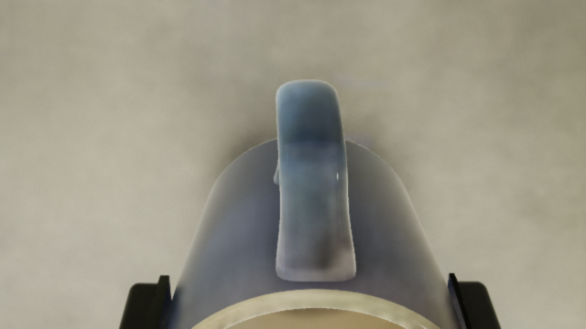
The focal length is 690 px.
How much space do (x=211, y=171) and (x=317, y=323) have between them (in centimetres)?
5.1

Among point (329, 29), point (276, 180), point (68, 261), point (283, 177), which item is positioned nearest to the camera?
point (283, 177)

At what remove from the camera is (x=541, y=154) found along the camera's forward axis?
190 millimetres

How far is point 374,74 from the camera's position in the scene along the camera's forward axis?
17.9cm

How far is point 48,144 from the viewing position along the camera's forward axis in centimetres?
19.0

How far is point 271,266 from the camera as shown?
4.67 inches

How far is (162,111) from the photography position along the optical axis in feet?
0.606

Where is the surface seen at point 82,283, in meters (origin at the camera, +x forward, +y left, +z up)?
(0.214, 0.065, -0.037)

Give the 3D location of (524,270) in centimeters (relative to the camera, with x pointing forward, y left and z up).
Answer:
(21.0, -7.0, -3.2)

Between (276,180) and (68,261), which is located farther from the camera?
(68,261)

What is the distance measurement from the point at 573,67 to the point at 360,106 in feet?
0.181

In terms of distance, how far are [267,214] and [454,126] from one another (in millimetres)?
74

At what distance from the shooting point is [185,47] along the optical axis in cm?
17.6

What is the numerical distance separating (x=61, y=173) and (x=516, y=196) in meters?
0.129

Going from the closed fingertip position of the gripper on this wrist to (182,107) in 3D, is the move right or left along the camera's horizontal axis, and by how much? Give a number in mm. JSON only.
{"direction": "left", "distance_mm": 33}

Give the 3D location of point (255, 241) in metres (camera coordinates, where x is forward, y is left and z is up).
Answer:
(0.127, 0.007, -0.014)

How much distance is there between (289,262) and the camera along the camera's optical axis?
113 mm

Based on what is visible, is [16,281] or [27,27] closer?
[27,27]

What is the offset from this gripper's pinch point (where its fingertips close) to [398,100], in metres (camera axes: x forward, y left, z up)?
(0.028, -0.024, 0.048)

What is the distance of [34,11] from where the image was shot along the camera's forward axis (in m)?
0.171

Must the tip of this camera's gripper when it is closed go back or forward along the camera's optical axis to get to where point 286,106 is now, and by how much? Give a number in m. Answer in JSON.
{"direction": "back", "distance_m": 0.040}

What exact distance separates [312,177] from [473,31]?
0.085 m

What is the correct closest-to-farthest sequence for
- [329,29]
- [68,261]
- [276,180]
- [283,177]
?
[283,177] → [276,180] → [329,29] → [68,261]

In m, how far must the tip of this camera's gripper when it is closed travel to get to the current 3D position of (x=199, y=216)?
0.059

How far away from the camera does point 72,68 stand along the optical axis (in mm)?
179

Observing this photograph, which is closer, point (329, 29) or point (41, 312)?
point (329, 29)
